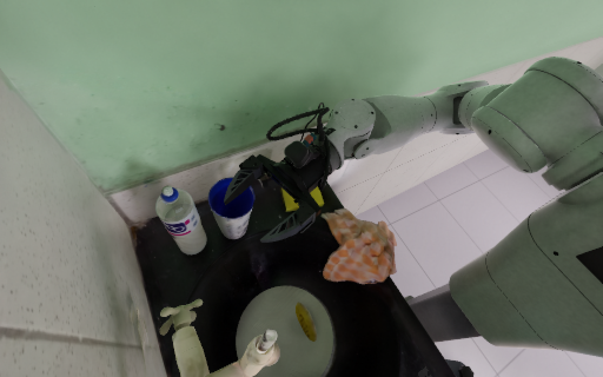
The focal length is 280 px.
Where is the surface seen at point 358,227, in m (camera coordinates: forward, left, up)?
(0.722, -0.148, -0.102)

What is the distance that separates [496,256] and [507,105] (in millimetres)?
238

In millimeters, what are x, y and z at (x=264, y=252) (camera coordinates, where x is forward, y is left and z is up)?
(749, 100, -173)

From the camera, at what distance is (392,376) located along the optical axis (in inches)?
23.34

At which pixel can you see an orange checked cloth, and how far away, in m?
(363,243), 0.702 m

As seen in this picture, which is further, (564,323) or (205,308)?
(205,308)

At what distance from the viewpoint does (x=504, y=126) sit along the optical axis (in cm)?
35.2

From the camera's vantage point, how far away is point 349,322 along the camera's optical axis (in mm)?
741

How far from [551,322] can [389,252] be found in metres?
0.338

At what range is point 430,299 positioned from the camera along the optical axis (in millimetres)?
652

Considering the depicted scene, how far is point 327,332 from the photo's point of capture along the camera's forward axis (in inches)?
29.62

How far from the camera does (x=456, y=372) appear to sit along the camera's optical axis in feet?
4.282

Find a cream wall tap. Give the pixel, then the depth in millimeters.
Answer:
(254,358), 291 millimeters

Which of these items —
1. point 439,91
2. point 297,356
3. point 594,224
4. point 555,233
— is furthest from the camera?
point 297,356

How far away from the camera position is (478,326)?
1.723 feet

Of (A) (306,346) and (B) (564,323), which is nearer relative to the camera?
(B) (564,323)

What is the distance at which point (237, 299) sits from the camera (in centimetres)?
73.6

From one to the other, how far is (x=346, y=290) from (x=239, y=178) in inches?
18.41

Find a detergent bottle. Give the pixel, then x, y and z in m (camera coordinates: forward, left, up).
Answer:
(179, 215), at (0.489, 0.214, -0.047)

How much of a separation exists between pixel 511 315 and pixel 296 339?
49.1cm

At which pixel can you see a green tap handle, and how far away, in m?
(180, 313), 0.355 m
